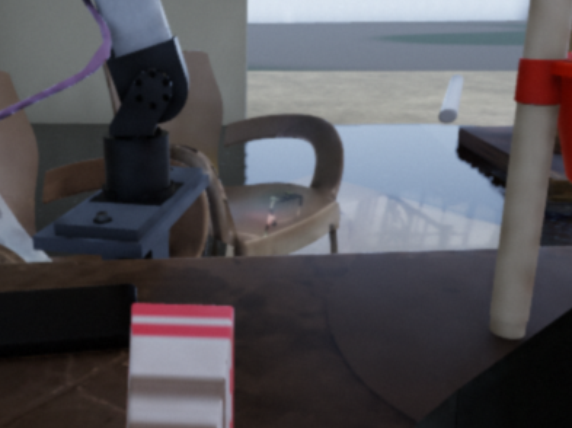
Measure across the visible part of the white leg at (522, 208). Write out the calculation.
Physical size ~ 13.6 cm
Edge pixels: (504, 337), (538, 104)
Size in pixels = sqrt((538 - 504)**2 + (337 - 104)**2) = 235 px
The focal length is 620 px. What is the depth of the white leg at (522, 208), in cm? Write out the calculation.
Depth = focal length * physical size / size in pixels = 620 * 13.6 / 235 = 35.9 cm
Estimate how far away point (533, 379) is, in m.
0.06
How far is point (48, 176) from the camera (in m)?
1.25
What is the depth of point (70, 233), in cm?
51.8
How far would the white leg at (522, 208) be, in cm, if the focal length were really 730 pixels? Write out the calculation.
Depth = focal length * physical size / size in pixels = 730 * 13.6 / 235 = 42.2 cm
